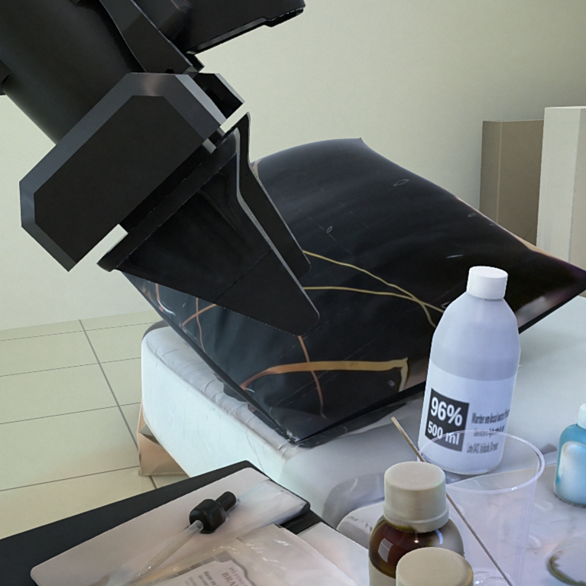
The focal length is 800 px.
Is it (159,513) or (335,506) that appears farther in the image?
(335,506)

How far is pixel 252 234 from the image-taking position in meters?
0.266

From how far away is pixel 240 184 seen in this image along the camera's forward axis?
13.97 inches

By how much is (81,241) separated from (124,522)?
35.6 cm

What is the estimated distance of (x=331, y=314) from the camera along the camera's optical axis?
2.583 feet

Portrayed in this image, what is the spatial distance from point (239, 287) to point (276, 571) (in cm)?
24.5

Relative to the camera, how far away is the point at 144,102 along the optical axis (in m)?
0.214

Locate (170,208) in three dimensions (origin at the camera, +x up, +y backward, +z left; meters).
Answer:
(0.026, -0.243, 0.037)

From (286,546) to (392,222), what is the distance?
0.490m

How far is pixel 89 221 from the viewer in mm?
223

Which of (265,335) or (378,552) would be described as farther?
(265,335)

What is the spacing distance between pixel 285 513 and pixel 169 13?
355 mm

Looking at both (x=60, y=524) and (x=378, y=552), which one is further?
(x=60, y=524)

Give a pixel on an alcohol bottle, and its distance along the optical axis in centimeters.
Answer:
(460, 393), 64.0 centimeters

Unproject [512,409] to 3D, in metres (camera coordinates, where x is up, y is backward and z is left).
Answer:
(-0.114, -0.784, -0.215)

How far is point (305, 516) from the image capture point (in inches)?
21.27

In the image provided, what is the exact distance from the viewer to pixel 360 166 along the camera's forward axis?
106.6 cm

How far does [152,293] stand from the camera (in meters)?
0.999

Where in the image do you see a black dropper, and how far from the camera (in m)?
(207, 515), 0.513 m
